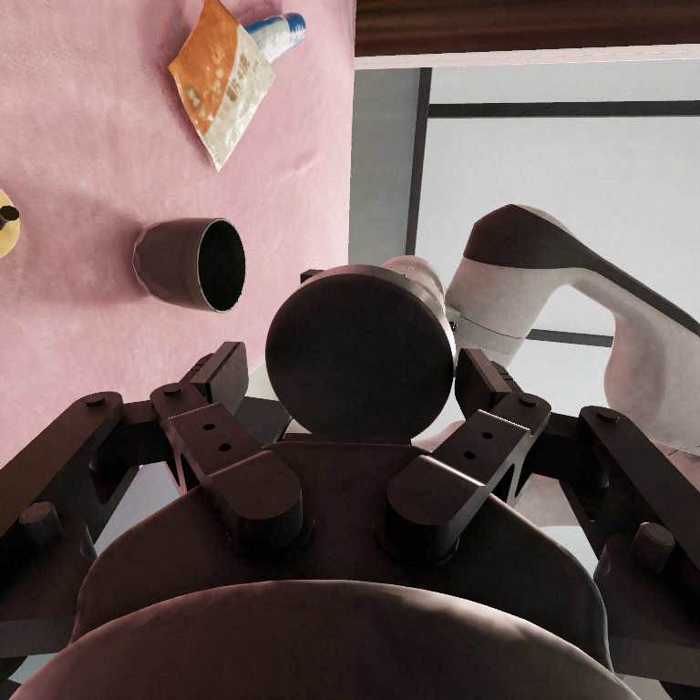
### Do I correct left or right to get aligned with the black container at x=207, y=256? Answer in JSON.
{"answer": "left"}

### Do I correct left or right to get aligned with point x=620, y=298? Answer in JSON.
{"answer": "right"}

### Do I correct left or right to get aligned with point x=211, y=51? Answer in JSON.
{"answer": "left"}

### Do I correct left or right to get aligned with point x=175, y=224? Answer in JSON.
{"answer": "left"}

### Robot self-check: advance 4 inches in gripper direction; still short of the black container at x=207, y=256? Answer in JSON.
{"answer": true}

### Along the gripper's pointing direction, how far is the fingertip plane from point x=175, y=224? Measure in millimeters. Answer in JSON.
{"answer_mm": 150}

